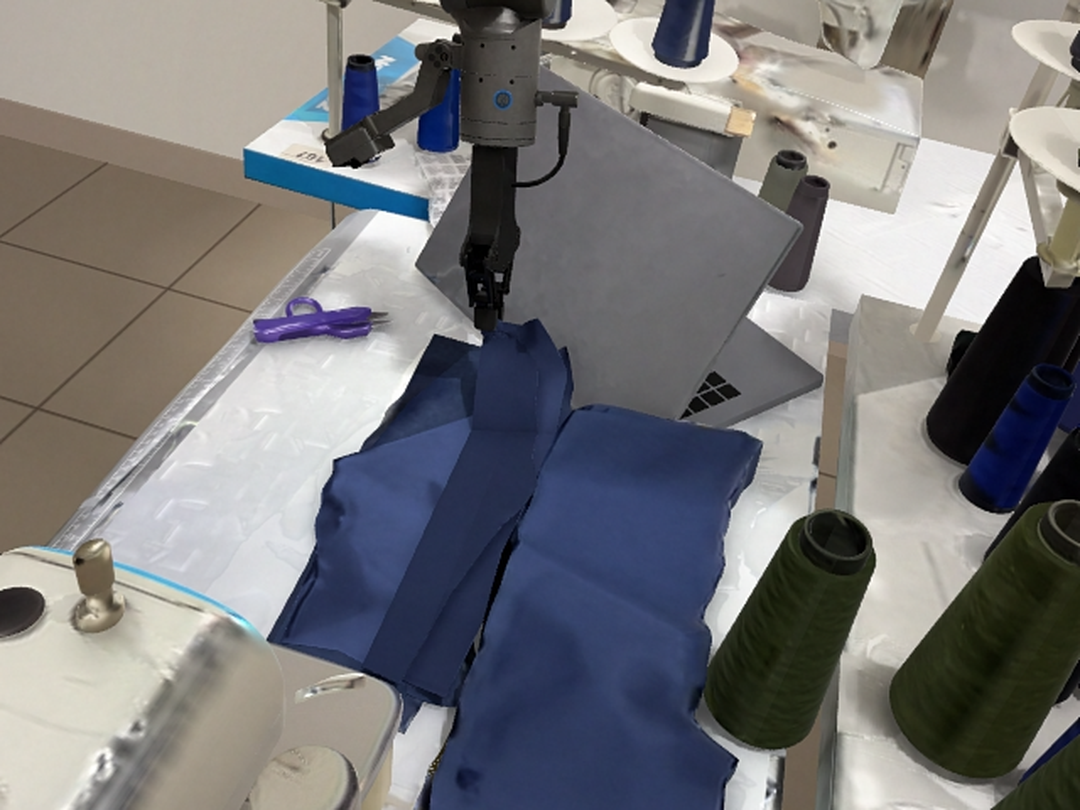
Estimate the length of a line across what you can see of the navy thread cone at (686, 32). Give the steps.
Real size ~ 5.0 cm
Edge pixels: (656, 29), (710, 36)
Size in pixels = sqrt((710 - 656)**2 + (36 - 29)**2) = 54 px
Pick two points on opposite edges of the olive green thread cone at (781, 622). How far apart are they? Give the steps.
Real size ~ 5.8 cm
Edge pixels: (742, 607), (843, 646)
Size in pixels = sqrt((843 - 742)**2 + (646 - 607)**2) = 108 px
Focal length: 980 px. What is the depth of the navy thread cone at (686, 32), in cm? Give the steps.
Depth = focal length * real size / size in pixels = 980 * 5.0 / 54 = 90.7 cm
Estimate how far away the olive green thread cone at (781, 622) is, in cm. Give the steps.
Depth = focal length * real size / size in pixels = 980 * 5.8 / 108 = 52.6 cm
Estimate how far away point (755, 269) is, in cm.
71.3
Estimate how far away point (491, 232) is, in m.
0.736
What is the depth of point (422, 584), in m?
0.655
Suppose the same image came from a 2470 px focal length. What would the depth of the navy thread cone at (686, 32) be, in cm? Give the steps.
Depth = focal length * real size / size in pixels = 2470 * 5.0 / 54 = 228.7 cm
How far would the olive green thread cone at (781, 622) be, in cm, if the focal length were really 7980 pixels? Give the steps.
Depth = focal length * real size / size in pixels = 7980 * 5.8 / 108 = 428.6 cm
